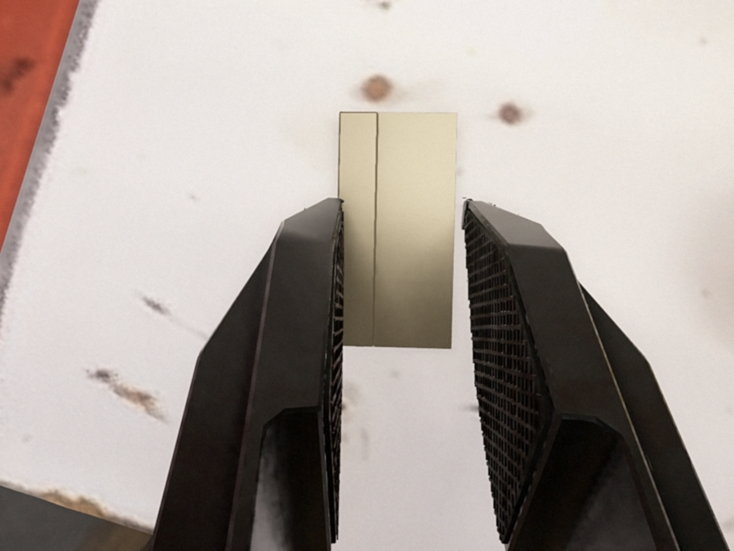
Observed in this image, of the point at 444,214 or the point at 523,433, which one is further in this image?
the point at 444,214

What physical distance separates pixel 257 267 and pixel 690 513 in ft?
0.181

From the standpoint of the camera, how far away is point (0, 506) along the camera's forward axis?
195mm

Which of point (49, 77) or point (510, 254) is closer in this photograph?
point (510, 254)

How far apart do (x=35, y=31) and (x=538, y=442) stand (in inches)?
3.98

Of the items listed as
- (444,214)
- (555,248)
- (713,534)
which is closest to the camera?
(713,534)

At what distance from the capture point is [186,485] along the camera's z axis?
0.057 metres

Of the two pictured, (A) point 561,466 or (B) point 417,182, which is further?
(B) point 417,182

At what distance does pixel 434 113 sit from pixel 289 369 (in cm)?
5.8

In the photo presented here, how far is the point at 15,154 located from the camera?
10.4 cm

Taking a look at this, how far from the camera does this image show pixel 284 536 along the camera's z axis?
6.7 cm

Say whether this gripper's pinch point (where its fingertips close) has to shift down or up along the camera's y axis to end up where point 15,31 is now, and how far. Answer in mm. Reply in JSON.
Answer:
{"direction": "up", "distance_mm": 29}

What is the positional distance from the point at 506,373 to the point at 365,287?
0.035 meters

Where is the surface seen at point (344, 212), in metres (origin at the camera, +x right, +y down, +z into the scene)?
(-0.004, -0.011, 0.102)

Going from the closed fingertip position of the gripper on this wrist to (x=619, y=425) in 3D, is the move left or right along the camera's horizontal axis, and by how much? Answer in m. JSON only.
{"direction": "right", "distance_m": 0.018}

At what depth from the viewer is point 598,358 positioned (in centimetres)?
6.1

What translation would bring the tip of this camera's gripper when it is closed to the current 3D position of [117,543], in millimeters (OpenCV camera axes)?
(-93, 106, 112)

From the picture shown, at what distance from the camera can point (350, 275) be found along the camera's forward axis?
0.337 ft

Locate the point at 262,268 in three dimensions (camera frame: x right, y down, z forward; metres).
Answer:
(-0.014, -0.001, 0.081)

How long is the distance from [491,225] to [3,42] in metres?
0.086

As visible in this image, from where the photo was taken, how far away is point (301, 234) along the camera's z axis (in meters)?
0.079

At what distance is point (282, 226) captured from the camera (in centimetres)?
8.3

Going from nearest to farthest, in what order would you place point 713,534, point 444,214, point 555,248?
point 713,534
point 555,248
point 444,214

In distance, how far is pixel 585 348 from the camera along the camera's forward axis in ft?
0.204

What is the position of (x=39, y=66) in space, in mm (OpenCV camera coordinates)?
(-55, -35, 103)

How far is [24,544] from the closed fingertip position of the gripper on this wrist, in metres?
0.169
